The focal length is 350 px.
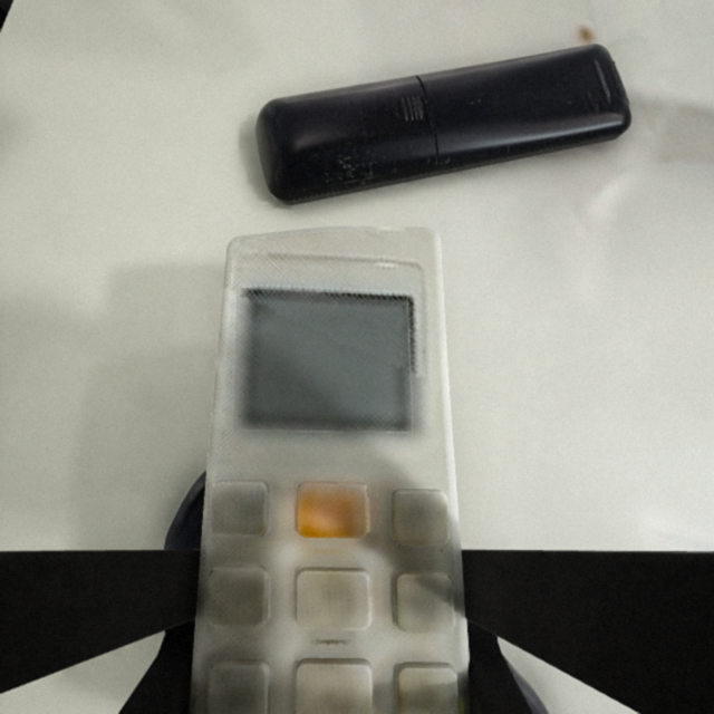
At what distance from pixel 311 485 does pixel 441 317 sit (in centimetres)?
3.6

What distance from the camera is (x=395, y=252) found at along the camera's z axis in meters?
0.064

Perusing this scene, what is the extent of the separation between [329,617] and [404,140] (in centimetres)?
13.5

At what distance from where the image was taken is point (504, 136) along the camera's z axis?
125 mm

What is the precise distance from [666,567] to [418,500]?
0.037 metres

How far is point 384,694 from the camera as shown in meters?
0.053

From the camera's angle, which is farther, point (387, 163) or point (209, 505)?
point (387, 163)

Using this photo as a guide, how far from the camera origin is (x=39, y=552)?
0.031m

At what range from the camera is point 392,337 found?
6.1 centimetres

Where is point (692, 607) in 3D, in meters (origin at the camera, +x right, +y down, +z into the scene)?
(0.020, 0.015, 0.020)

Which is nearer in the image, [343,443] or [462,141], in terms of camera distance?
[343,443]

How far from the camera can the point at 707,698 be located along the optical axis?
2.0 centimetres

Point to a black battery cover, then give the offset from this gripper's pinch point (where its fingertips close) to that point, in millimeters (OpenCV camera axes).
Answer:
(340, 154), offset (-1, -117, 46)

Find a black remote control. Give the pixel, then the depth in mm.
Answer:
(589, 109), 127 mm

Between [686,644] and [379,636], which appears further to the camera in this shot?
[379,636]

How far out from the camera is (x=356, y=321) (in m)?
0.061

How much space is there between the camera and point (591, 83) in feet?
0.421

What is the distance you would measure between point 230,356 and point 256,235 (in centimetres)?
2.3

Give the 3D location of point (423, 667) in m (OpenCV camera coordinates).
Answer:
(0.010, 0.047, 0.053)

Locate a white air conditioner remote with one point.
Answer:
(345, 629)
